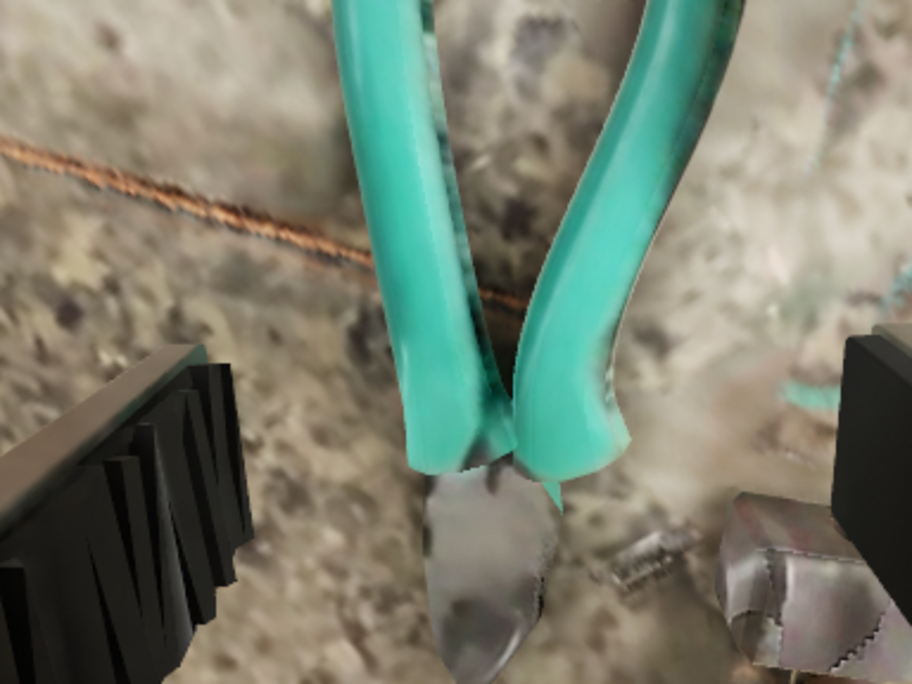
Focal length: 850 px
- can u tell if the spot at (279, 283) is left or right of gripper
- Going by the photo, left.
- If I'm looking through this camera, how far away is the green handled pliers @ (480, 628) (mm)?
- 142 mm, roughly.
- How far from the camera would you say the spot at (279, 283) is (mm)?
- Roughly 136 mm.
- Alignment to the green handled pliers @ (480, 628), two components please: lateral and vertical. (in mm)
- The move is 9 mm to the left and 54 mm down.
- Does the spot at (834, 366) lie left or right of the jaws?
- Right, no doubt.
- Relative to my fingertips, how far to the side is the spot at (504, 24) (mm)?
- 4 mm to the left, roughly.
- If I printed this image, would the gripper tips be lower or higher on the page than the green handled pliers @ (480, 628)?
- The gripper tips are higher in the image.
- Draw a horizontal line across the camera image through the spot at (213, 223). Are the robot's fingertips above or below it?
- In the camera image, the robot's fingertips are below the spot at (213, 223).
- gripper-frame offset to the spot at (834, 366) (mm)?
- Using the gripper's own axes, the move from the fingertips to the spot at (834, 366) is 50 mm to the right, 12 mm down and 55 mm forward.
